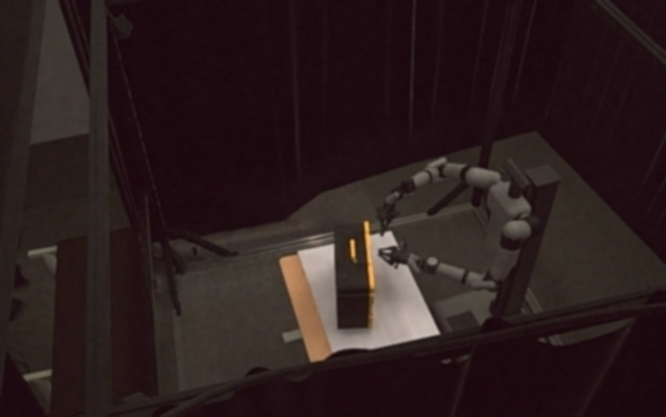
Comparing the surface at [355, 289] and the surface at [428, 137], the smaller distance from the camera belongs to the surface at [355, 289].
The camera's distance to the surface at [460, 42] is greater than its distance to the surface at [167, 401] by 9.1ft.
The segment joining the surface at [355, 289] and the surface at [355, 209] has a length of 5.6ft.
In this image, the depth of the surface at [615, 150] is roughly 14.4ft.
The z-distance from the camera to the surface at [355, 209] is 15.0ft.
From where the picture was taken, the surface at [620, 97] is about 13.9ft away.
